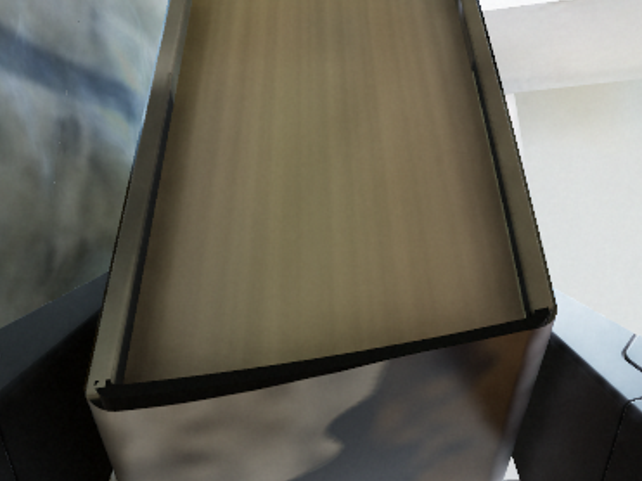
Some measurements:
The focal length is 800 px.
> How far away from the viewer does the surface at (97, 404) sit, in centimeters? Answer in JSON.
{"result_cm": 8.3}
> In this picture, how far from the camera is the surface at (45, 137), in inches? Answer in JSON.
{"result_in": 8.1}
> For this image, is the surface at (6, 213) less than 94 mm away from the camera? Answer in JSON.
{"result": false}
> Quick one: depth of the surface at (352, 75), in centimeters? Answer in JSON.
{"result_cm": 12.8}
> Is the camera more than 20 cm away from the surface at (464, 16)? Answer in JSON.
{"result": false}
